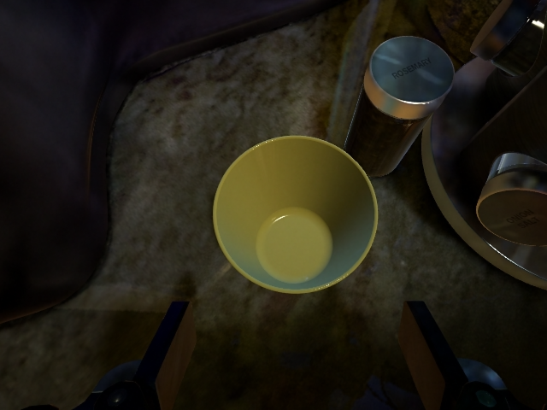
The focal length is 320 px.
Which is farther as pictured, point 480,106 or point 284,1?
point 284,1

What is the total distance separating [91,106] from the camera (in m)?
0.244

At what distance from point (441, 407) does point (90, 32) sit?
31.1 cm

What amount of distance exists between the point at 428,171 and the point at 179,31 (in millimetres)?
241

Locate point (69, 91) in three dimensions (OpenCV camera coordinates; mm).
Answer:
(-133, -74, 221)

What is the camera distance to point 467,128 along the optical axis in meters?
0.224

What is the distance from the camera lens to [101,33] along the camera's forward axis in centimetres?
26.3

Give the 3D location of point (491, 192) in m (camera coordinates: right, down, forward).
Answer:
(0.110, -0.006, 0.157)

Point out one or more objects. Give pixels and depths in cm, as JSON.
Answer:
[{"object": "yellow plastic cup", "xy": [273, 213], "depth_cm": 23.1}, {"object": "spice jar", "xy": [383, 141], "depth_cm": 19.2}]

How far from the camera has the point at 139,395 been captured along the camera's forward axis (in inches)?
3.57

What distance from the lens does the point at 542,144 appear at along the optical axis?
0.146 metres

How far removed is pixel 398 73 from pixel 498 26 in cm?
8.4

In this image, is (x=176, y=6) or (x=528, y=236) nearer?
(x=528, y=236)

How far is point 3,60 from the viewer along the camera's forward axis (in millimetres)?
178

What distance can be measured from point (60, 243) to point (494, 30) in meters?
0.295

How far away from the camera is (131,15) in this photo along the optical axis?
0.285 metres

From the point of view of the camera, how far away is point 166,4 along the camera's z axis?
301 millimetres

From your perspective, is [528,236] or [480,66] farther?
[480,66]
